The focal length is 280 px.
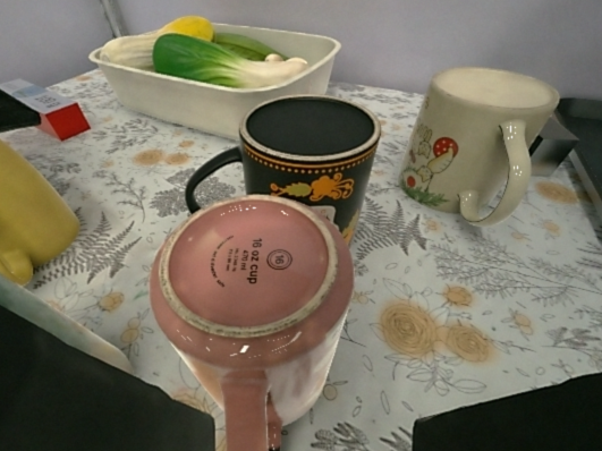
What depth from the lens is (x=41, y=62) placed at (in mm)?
563

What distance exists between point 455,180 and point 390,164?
0.102 meters

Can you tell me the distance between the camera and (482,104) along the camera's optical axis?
0.785 ft

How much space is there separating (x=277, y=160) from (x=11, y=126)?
0.308m

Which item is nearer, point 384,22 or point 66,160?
point 66,160

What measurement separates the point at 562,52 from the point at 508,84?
0.281 m

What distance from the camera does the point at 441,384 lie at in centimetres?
19.4

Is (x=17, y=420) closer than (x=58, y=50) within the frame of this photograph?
Yes

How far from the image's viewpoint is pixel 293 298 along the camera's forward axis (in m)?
0.106

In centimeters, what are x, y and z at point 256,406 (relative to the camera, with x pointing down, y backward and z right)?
(6.6, -10.0, -1.7)

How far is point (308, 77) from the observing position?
0.392 metres

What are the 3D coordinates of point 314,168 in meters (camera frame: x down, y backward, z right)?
(-0.035, -0.177, 0.007)

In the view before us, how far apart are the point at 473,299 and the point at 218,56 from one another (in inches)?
17.27

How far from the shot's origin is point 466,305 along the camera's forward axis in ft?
0.777

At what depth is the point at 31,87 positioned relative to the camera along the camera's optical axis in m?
0.428

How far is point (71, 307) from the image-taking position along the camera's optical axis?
216 millimetres

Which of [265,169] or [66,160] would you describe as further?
[66,160]
